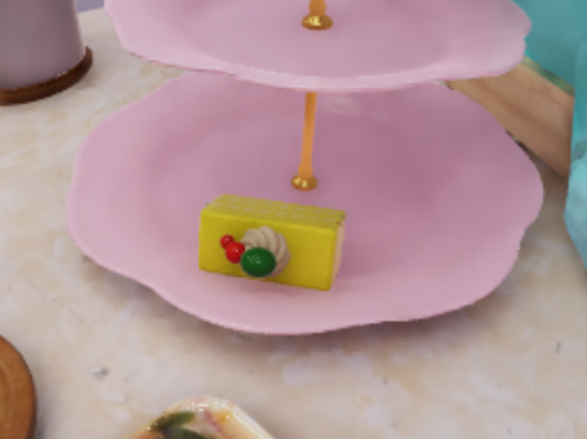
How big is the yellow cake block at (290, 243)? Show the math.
Actual size ≈ 6.4 cm
Opposite edges: (199, 231), (341, 251)
Apparent size = √((341 − 199)² + (251 − 231)²) = 143 px
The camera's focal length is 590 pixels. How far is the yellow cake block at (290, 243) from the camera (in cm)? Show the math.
Depth = focal length × actual size / apparent size = 590 × 6.4 / 143 = 26.4 cm
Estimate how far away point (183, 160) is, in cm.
35.6
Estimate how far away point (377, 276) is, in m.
0.276
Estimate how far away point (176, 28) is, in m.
0.251
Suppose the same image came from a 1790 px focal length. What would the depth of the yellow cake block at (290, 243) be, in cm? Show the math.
Depth = focal length × actual size / apparent size = 1790 × 6.4 / 143 = 80.1 cm
